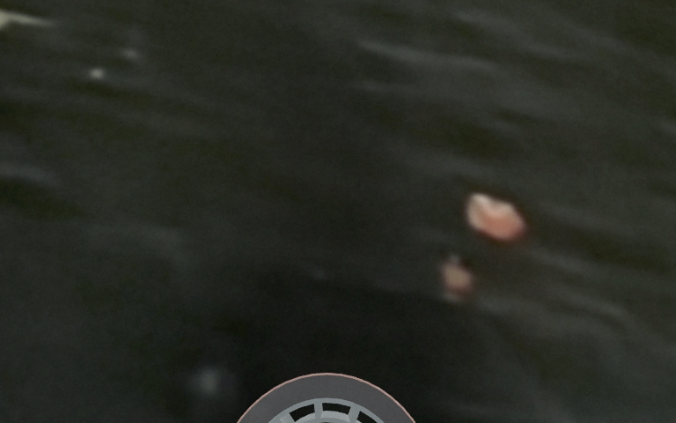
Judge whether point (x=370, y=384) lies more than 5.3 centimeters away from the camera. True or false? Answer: True.
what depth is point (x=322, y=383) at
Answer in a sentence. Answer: That's 9.0 centimeters.
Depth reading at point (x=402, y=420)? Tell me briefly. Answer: Depth: 8.8 centimeters.
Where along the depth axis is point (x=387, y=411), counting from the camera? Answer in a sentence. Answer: It's about 8.8 centimeters away.
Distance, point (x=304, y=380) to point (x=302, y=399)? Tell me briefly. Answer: 0.4 centimeters
